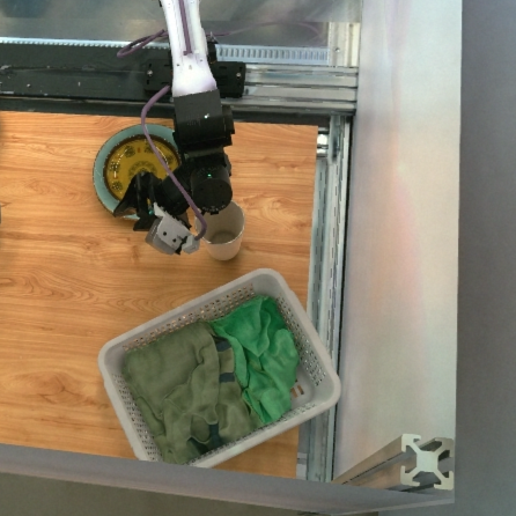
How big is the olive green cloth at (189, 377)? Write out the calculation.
Real span ≈ 20.9 cm
Edge pixels: (168, 333), (221, 445)
Span in pixels = sqrt((221 - 168)^2 + (445 - 333)^2) = 124 px
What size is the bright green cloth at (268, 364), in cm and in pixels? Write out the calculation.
Real span ≈ 19.6 cm
Edge pixels: (240, 305), (289, 409)
Span in pixels = sqrt((289 - 240)^2 + (409 - 305)^2) = 115 px
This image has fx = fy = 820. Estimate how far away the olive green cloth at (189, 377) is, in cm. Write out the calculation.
Distance = focal length * real span / span in pixels = 820 * 20.9 / 124 = 138.2 cm
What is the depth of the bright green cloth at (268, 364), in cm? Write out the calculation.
Distance = focal length * real span / span in pixels = 820 * 19.6 / 115 = 139.8 cm
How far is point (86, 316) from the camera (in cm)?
152.9
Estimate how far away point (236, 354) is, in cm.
141.3
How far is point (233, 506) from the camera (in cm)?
211.5
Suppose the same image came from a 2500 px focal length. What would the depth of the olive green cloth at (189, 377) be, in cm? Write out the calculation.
Distance = focal length * real span / span in pixels = 2500 * 20.9 / 124 = 421.4 cm
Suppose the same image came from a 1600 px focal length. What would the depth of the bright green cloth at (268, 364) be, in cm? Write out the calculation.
Distance = focal length * real span / span in pixels = 1600 * 19.6 / 115 = 272.7 cm
